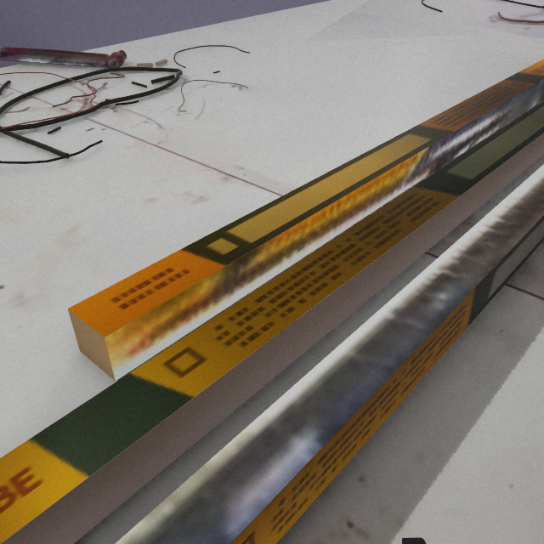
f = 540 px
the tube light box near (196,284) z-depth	43.7 cm
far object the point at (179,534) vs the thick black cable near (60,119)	the thick black cable near (60,119)
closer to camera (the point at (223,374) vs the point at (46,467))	the point at (46,467)
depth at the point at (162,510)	27.1 cm
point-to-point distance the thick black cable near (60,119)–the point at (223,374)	67.7 cm
